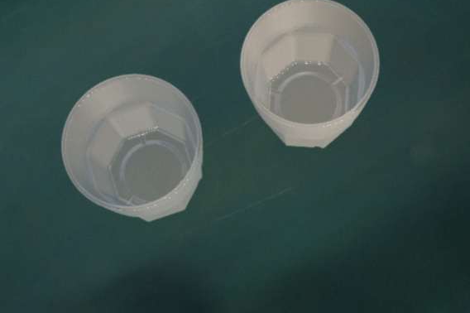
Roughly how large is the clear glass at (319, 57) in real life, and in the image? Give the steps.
True size ≈ 8.5 cm
Edges: (258, 112), (362, 20)
Apparent size = √((362 - 258)² + (112 - 20)²) = 139 px
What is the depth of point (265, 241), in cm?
63.7
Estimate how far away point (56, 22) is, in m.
0.68
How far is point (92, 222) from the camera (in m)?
0.64
